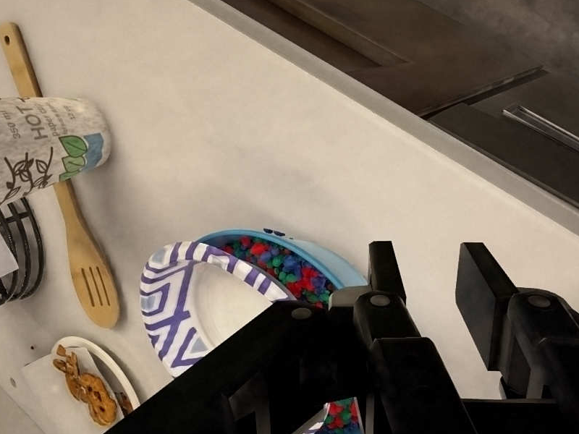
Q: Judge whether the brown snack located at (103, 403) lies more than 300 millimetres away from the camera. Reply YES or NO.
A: YES
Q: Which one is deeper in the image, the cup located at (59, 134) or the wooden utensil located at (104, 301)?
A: The wooden utensil
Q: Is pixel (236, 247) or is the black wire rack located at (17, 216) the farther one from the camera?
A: The black wire rack located at (17, 216)
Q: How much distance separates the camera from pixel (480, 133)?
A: 368 millimetres
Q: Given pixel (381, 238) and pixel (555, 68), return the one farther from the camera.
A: Pixel (555, 68)
